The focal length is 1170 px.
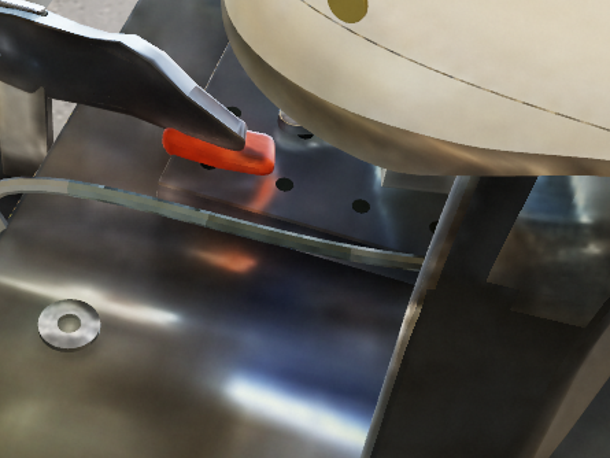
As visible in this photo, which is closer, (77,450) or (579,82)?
(579,82)

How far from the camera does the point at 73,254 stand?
360 mm

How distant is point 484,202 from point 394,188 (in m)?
0.112

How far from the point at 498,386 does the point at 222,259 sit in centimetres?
13.4

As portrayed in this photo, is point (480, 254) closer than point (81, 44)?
Yes

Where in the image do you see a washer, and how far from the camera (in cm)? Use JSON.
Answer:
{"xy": [70, 339], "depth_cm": 33.6}

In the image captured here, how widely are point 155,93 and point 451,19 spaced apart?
22.8 cm

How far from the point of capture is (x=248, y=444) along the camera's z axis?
0.324m

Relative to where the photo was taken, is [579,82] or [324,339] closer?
[579,82]

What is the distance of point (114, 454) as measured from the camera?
12.46 inches

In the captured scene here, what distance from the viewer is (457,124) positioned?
0.585ft

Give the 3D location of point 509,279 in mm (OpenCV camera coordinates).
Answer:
(44, 11, 254)

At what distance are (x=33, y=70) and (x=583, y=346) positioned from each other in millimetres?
209

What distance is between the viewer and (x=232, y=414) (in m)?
0.330

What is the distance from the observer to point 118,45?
35.7 centimetres

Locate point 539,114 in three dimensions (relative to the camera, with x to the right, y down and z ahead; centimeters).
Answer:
(3.1, -1.5, 15.6)

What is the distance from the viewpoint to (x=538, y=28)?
144mm

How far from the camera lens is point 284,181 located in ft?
1.229
